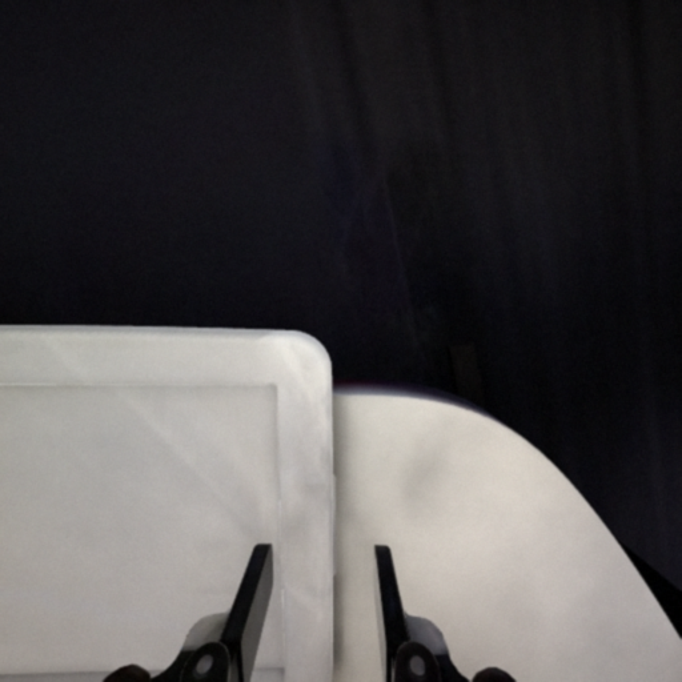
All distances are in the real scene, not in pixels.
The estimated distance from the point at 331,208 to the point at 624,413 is 116cm.
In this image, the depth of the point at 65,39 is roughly 77cm.
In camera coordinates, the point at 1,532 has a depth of 14cm.
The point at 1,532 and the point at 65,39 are 125cm apart.
